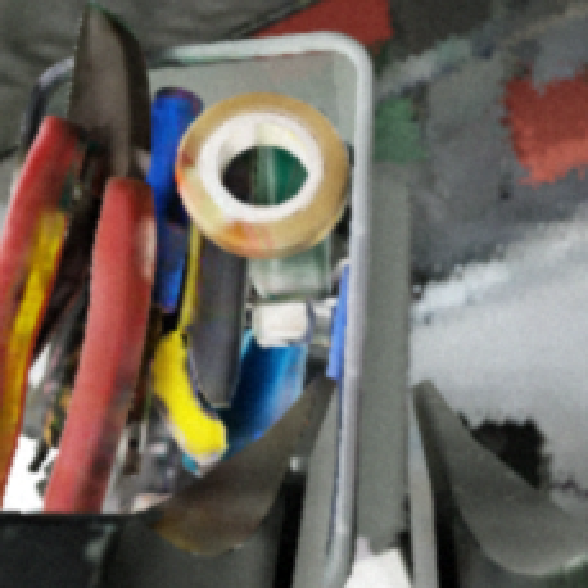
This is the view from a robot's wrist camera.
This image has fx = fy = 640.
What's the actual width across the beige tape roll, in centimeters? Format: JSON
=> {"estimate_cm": 4.9}
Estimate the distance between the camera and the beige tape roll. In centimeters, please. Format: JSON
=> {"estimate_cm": 18.3}
